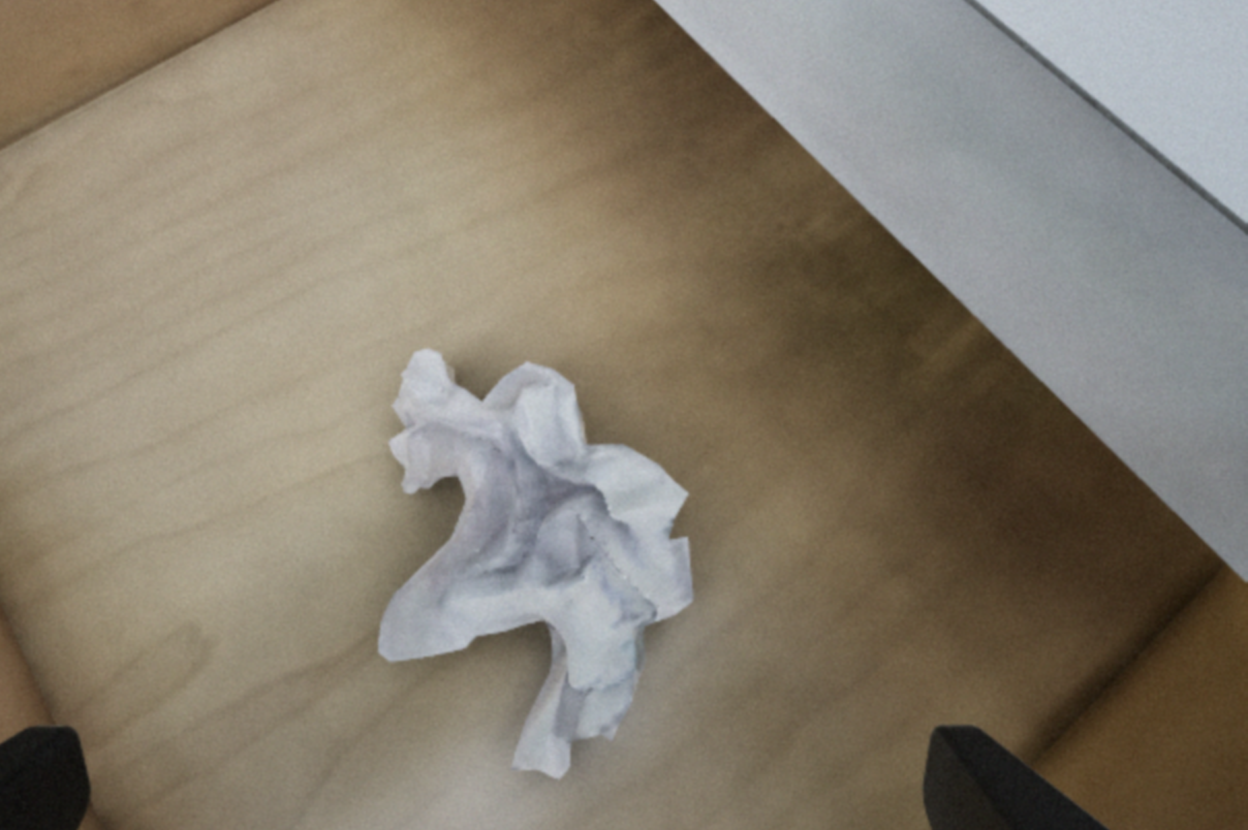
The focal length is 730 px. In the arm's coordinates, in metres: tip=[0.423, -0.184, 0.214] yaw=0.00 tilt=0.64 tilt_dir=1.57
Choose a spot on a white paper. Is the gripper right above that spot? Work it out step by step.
White paper: pixel (581, 525)
Going straight down, the gripper lands at: (553, 664)
Error right in the image ≈ 0.007 m
Error up in the image ≈ 0.032 m
Image right, in the arm's axes = (cos(yaw), sin(yaw)) = (cos(0.00), sin(0.00)) = (1.000, 0.000)
Image up, in the arm's axes = (-sin(yaw), cos(yaw)) = (0.000, 1.000)
Move = error right · image right + error up · image up = 0.007 · (1.000, 0.000) + 0.032 · (0.000, 1.000) = (0.007, 0.032) m
Target = tip + move = (0.423, -0.184) + (0.007, 0.032) = (0.430, -0.152) m
Length of the move = √(0.007² + 0.032²) = 0.033 m
Lined up (within 0.02 m)? 0.033 ≥ 0.02, so no
